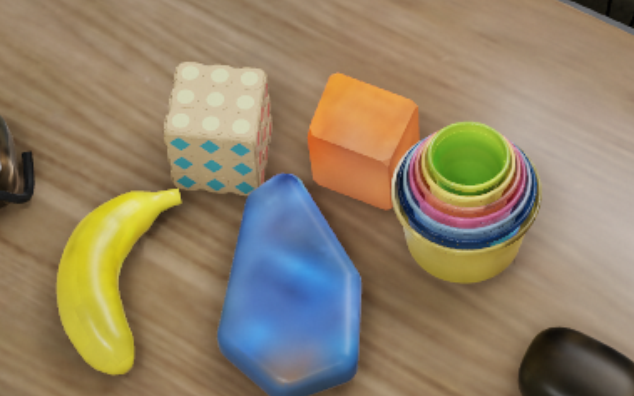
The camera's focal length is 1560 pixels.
Operator: Do you think the black earbud case at (572,376) or the spot at pixel (166,30) is closer to the camera? Reply in plain English.
Robot: The nearer one is the black earbud case at (572,376).
Operator: Using depth, how far is the orange cube at (347,131) from the black earbud case at (572,376)? Reply in plain English.
Robot: Around 0.200 meters.
Operator: Checking: how far is the patterned cube at (216,124) from the blue faceted block at (315,323)? Reply in plain English.
Robot: It's about 0.138 meters.
Operator: Depth estimate for the orange cube at (347,131), please. Reply in plain English.
Robot: It's 0.943 meters away.
